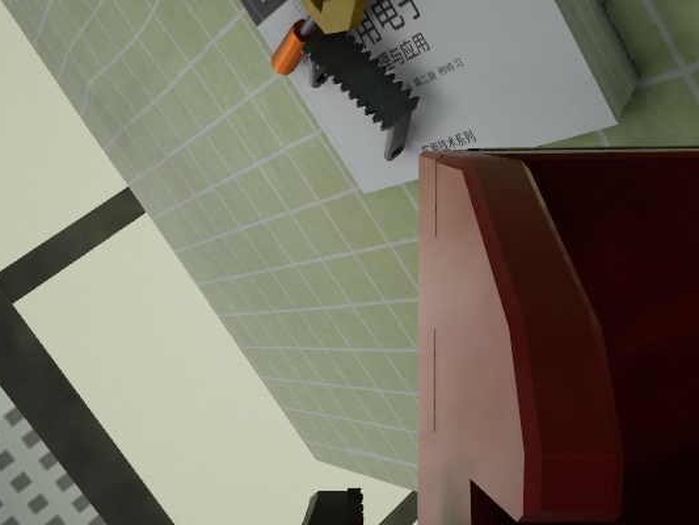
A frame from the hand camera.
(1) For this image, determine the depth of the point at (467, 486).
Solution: About 8.8 cm
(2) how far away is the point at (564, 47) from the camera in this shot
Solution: About 28.9 cm
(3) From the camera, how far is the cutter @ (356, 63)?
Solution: About 36.9 cm
